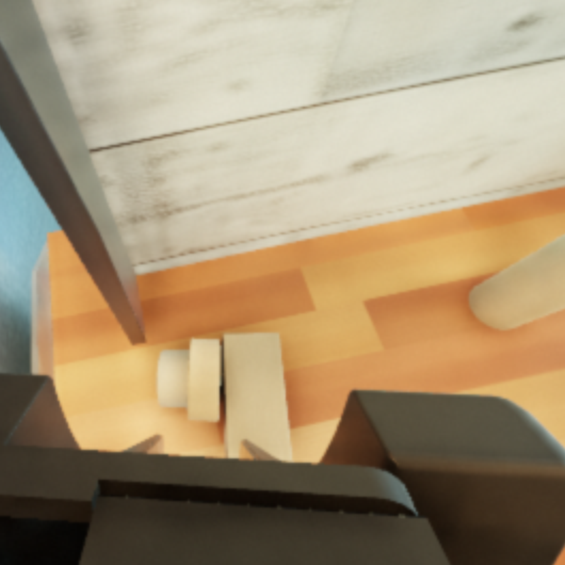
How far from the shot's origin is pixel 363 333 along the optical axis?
252mm

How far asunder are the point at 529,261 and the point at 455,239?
0.208 feet

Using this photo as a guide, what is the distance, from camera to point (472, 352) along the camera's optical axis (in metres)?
0.261

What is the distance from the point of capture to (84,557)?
2.9cm

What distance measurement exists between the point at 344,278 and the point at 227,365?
102 mm

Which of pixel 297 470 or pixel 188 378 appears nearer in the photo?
pixel 297 470

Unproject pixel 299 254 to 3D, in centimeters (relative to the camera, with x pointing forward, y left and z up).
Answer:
(26.4, -0.3, 1.9)

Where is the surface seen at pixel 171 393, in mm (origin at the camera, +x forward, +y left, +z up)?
(187, 59, -55)

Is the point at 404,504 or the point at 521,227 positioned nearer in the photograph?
the point at 404,504

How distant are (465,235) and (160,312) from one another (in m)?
0.205

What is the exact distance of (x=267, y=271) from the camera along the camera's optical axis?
25.5 centimetres

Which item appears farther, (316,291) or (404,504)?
(316,291)

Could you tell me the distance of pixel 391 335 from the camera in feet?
0.837

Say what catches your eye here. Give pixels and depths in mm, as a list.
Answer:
- hollow ring (210, 352): 190 mm
- short cylinder (167, 374): 187 mm

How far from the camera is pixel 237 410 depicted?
0.629ft

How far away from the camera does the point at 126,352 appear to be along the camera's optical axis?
21.6 centimetres

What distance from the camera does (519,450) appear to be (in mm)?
48

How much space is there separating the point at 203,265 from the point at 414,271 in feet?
0.437
